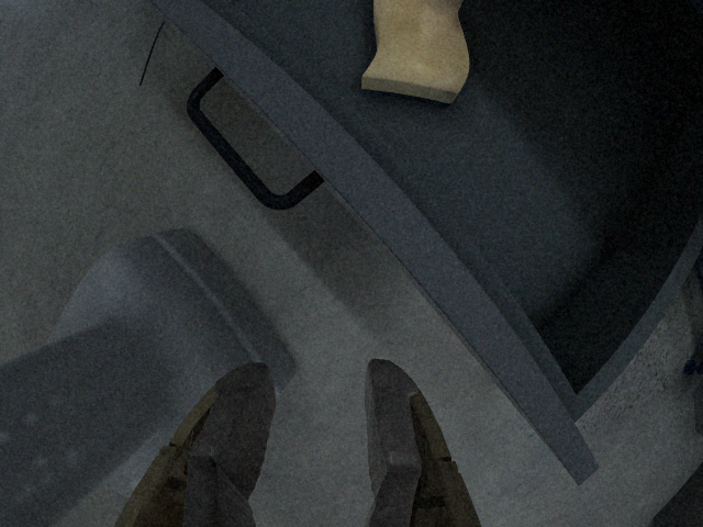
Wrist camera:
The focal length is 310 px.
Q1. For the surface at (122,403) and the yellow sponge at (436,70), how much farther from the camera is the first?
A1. Around 0.057 m deeper.

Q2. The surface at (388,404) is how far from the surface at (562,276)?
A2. approx 0.230 m

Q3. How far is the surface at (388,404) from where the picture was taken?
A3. Approximately 0.079 m.

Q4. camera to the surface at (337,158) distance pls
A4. 0.112 m, roughly.

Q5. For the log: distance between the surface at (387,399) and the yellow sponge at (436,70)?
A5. I'd say 0.210 m.

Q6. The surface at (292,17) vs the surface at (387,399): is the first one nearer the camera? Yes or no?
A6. no

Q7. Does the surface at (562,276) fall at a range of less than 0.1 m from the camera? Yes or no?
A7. no

